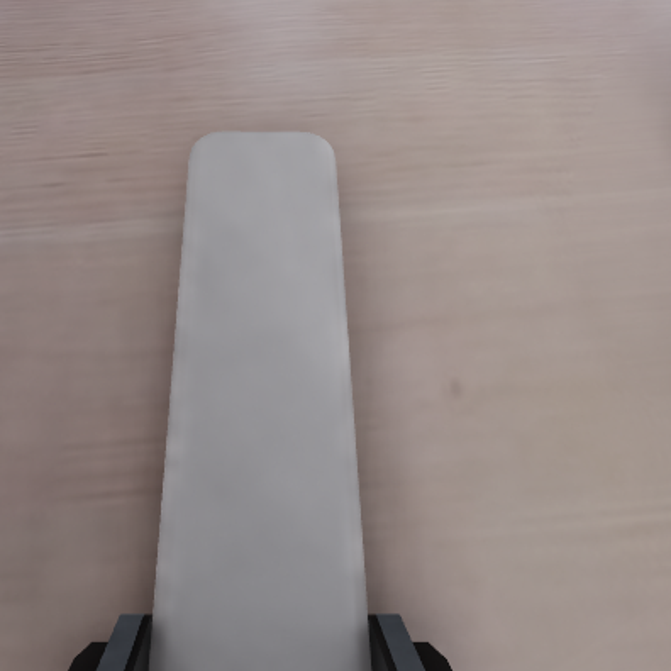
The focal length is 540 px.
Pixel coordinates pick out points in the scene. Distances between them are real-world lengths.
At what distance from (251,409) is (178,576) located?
39 mm

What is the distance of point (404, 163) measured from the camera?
0.199 metres

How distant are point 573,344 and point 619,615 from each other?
72 mm

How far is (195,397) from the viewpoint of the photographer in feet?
0.425

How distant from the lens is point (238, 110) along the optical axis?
201 mm

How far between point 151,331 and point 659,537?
0.493ft

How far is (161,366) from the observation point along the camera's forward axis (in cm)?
16.0

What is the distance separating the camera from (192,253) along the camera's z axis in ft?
0.471

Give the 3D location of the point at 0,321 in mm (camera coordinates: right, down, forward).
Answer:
(-107, -4, 158)

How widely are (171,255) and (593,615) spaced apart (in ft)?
0.502

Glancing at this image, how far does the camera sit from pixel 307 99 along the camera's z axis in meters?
0.207

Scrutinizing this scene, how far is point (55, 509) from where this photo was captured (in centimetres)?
14.1

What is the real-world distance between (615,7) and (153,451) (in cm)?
26.3

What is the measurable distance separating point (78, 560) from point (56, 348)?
2.41 inches

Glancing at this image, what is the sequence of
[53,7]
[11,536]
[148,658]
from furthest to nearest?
[53,7], [11,536], [148,658]

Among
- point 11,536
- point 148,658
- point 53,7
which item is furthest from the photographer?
point 53,7

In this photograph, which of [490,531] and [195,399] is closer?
[195,399]

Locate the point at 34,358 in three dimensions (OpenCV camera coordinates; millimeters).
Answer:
(-93, 7, 155)

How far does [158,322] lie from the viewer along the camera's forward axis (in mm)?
165

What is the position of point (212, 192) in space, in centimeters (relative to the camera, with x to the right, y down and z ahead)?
(-3.7, -4.2, 15.2)

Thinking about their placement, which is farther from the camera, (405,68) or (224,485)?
(405,68)

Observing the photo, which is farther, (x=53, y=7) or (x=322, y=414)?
(x=53, y=7)

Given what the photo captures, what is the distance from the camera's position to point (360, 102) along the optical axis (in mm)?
209
